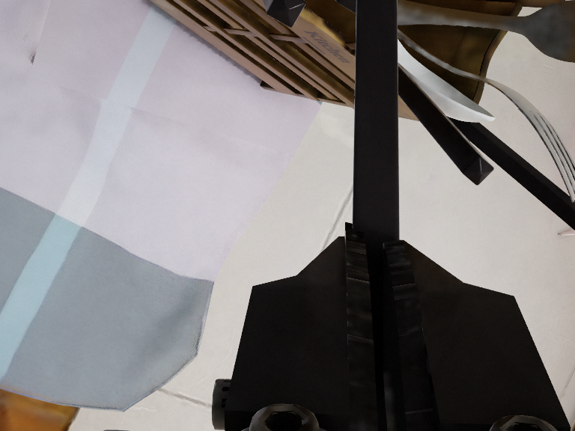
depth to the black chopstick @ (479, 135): 0.353 m
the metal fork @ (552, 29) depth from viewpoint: 0.361 m
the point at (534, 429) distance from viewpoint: 0.067 m
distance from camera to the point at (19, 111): 0.383 m
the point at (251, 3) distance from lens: 0.339 m
